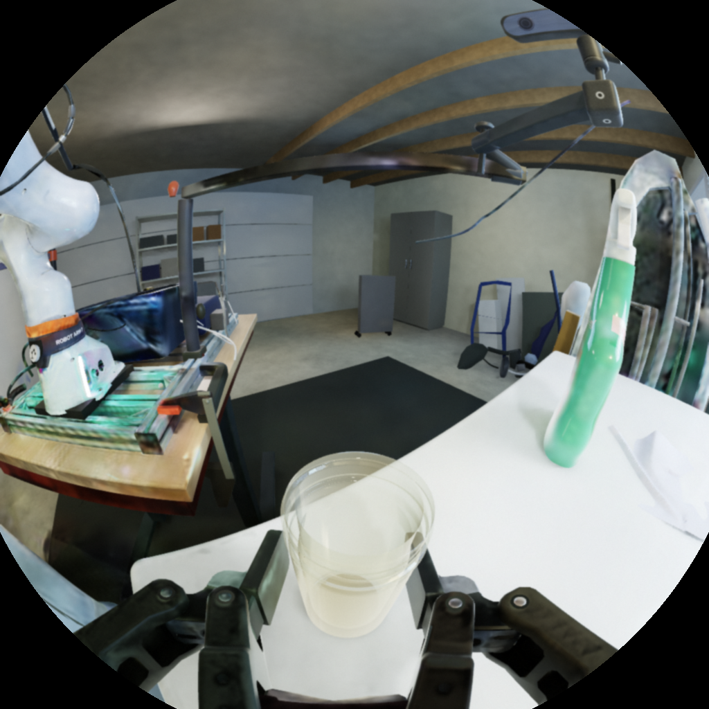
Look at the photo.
<question>in gripper-cam coordinates, is the surface at 588,524 an up move or a down move?</question>
<answer>Camera frame says down.</answer>
<question>Should you shift left or right to be lined up with the paper towel sheet at 642,460?</question>
<answer>My answer: right.</answer>
<question>Figure out the distance from the fingertips to the green spray bottle at 602,359. (Unit: centimeters)</question>
<answer>About 22.7 cm from the green spray bottle at 602,359.</answer>
<question>Forward distance along the gripper's pointing direction, fingertips to the paper towel sheet at 642,460? (Unit: centimeters)</question>
<answer>Roughly 6.9 cm ahead of the tips.</answer>
